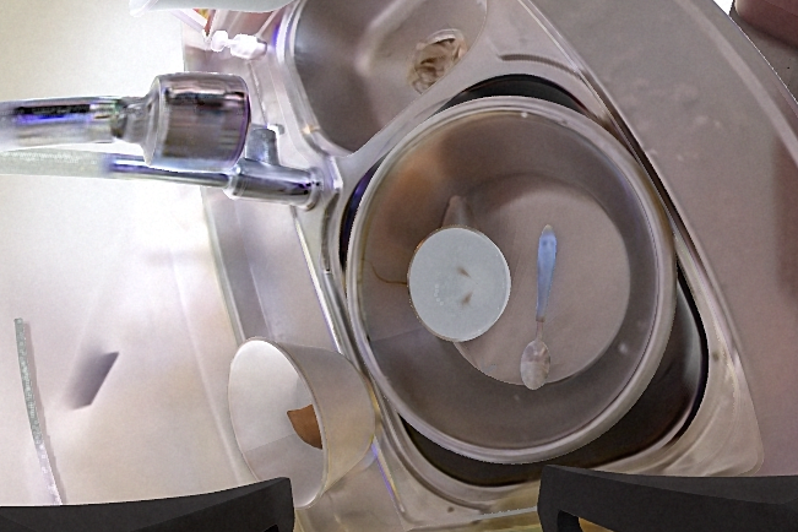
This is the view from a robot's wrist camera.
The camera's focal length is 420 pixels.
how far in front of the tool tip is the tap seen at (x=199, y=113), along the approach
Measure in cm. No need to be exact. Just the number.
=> 8
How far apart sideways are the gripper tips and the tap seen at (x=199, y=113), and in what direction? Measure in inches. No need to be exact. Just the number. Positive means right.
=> -4
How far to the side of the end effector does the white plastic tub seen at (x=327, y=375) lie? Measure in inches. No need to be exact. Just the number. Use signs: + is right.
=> -3
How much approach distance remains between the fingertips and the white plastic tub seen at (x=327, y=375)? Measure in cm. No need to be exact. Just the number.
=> 27
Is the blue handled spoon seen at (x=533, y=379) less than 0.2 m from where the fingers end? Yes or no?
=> No.
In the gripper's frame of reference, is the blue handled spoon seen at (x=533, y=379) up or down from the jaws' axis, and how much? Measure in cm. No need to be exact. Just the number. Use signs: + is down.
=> 5
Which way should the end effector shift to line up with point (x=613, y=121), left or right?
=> right
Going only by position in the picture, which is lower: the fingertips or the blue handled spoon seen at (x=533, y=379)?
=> The fingertips.
